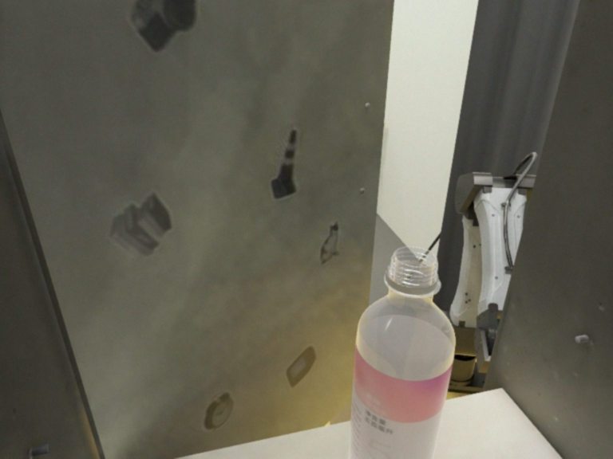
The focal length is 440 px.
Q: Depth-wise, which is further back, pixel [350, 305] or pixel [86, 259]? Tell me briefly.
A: Pixel [350, 305] is the farther one.
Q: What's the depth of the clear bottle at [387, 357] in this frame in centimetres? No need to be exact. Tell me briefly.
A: About 25 cm from the camera.
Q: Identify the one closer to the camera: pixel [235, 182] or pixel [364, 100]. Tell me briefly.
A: Pretty sure it's pixel [235, 182].
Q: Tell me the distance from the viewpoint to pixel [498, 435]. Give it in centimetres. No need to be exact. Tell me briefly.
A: It's roughly 37 cm from the lens.
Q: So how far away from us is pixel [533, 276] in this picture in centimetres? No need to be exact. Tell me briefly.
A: The depth is 36 cm.
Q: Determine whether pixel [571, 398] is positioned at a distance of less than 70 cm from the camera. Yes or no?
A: yes
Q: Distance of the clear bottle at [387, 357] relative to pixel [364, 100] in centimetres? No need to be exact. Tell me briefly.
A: My estimate is 28 cm.
